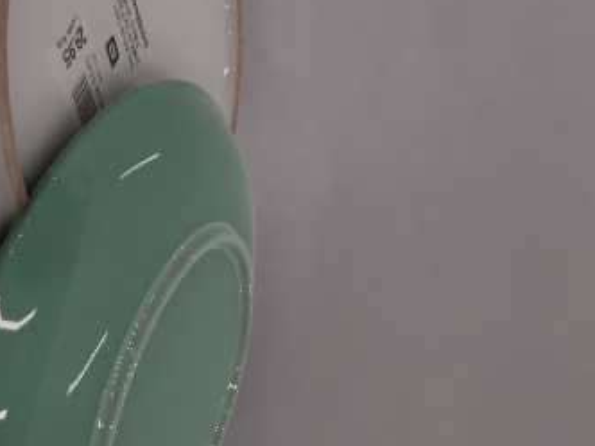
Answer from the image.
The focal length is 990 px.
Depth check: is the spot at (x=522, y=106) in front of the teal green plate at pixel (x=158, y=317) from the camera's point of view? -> no
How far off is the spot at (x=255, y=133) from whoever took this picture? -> 337 mm
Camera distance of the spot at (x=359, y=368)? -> 331 mm
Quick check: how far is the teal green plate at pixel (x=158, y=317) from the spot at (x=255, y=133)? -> 136 mm
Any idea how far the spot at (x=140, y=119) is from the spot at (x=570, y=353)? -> 170 mm
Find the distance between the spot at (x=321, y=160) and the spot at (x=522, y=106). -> 66 mm
